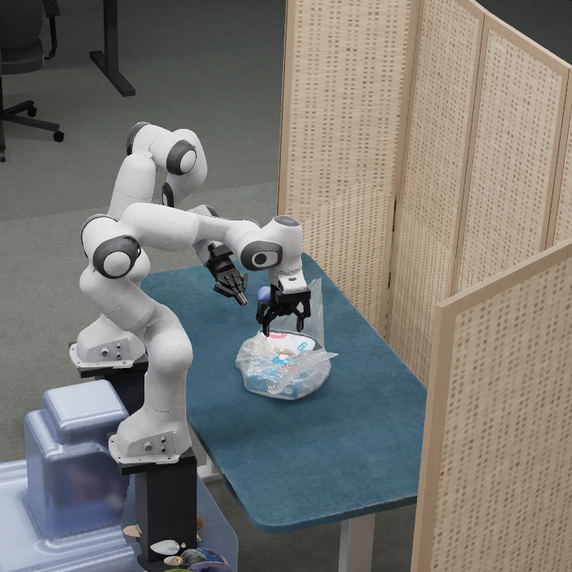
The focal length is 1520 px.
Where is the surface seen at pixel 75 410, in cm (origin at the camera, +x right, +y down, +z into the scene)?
(-58.8, 34.8, 424.1)

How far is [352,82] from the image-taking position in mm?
5060

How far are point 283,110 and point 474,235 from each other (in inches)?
32.50

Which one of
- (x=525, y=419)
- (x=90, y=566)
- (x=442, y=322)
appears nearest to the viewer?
(x=442, y=322)

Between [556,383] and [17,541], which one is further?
[17,541]

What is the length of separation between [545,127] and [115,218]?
1.235 metres

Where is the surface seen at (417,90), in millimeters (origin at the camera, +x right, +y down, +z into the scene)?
(435, -648, 5027)

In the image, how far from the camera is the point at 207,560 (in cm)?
421.0

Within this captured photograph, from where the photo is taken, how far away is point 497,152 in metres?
4.517

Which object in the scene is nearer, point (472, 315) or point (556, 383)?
point (472, 315)

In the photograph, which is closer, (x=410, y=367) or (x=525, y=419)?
(x=525, y=419)

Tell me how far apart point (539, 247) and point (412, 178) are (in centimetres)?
87.2

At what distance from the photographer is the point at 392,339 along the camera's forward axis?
5495mm

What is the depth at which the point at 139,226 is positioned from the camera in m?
3.750

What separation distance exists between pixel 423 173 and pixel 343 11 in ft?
1.951

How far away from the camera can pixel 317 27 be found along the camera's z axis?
16.294ft

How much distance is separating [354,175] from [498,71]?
0.912 m

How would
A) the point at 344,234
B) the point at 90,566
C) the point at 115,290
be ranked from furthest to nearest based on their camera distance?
the point at 344,234 → the point at 90,566 → the point at 115,290

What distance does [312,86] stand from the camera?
506.7cm

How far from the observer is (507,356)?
125.01 inches

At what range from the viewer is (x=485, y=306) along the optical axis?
304.2 centimetres

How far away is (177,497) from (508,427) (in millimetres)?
1194

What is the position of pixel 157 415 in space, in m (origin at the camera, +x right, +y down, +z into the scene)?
(-0.340, 0.344, 4.031)
